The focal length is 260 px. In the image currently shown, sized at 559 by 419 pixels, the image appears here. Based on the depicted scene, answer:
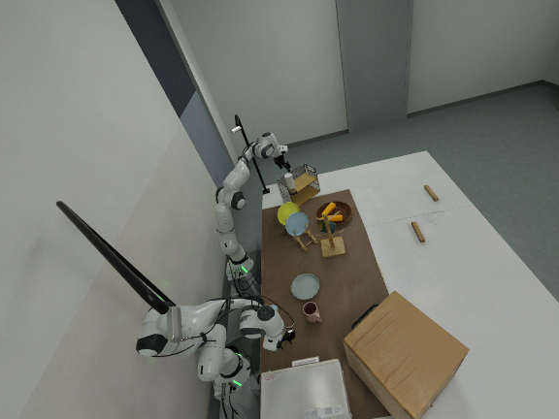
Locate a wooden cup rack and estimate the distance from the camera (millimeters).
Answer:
(330, 245), 1860 millimeters

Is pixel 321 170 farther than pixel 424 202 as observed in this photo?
Yes

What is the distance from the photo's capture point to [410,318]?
3.487ft

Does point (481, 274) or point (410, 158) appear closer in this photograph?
point (481, 274)

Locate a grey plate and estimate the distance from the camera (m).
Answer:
(303, 288), 1.680 m

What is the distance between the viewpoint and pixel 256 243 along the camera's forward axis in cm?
315.7

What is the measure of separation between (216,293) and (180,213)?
849 millimetres

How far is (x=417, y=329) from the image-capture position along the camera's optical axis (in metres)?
1.025

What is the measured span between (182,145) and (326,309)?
2.058 metres

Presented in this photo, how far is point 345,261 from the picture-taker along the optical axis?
174.6 centimetres

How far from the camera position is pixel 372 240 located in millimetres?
1812

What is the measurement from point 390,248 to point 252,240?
184.9 cm

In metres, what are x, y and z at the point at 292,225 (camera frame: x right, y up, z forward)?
(0.103, -0.120, 1.944)

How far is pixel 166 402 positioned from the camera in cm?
159.5

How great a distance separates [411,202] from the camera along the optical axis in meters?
1.965

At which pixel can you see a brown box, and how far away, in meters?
(409, 363), 0.952 meters

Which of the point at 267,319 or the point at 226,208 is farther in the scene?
the point at 226,208

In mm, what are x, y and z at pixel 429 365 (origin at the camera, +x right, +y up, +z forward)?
(560, -581, 928)

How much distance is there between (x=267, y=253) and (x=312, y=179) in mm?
747

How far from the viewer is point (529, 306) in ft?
4.049
